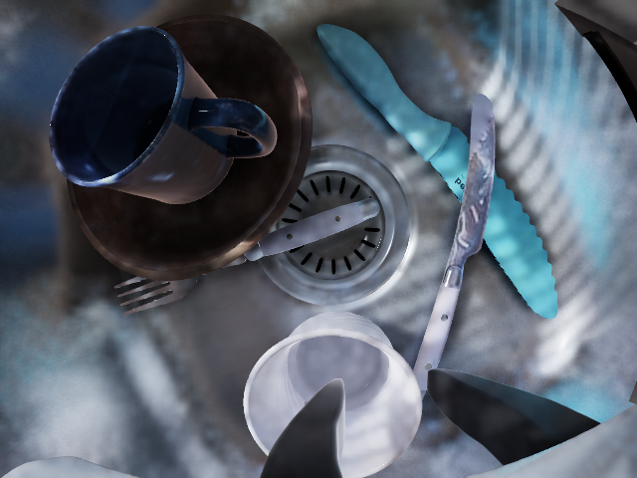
Query: left or right for the knife at pixel (484, 140)
Result: Right
Query: left or right for the dark mug at pixel (135, 114)
Result: Left
Query: left or right for the utensil at pixel (302, 231)
Result: Left
Query: left or right for point (471, 454)
Result: Right
Query: left or right for point (131, 265)
Result: Left
Query: left or right for point (250, 306)
Result: Left
Query: does the sink drain strainer at pixel (378, 178) fall within 9.7 inches of gripper tips
Result: Yes
Query: Would the gripper still be short of the blue knife at pixel (371, 70) after advancing 3.3 inches in the direction it points?
Result: No
